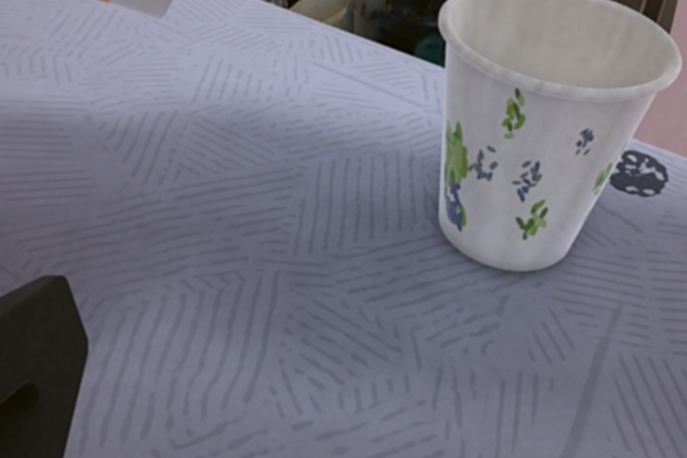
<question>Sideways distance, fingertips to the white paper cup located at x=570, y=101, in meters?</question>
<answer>Looks like 0.05 m right.</answer>
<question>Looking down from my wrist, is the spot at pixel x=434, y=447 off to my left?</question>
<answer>No</answer>
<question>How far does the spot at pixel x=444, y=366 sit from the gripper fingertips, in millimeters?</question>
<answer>Around 121 mm, I'd say.</answer>
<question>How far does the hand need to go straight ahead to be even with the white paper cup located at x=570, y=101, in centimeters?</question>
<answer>10 cm in the pointing direction.</answer>
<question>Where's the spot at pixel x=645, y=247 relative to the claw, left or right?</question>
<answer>Pretty sure it's right.</answer>
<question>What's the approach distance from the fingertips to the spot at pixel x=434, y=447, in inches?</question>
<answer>Approx. 2 in.</answer>
